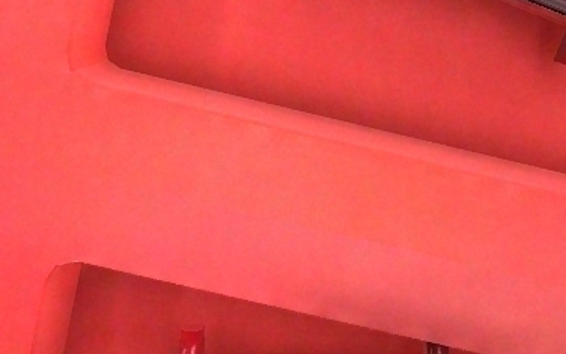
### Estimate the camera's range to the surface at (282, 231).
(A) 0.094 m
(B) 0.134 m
A

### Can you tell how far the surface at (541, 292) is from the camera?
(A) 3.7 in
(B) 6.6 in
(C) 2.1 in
A

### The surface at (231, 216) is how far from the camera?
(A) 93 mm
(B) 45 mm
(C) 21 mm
A

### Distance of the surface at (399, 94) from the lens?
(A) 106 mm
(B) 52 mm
A

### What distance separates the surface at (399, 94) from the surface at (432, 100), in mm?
3 mm

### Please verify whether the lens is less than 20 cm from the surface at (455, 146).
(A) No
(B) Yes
B

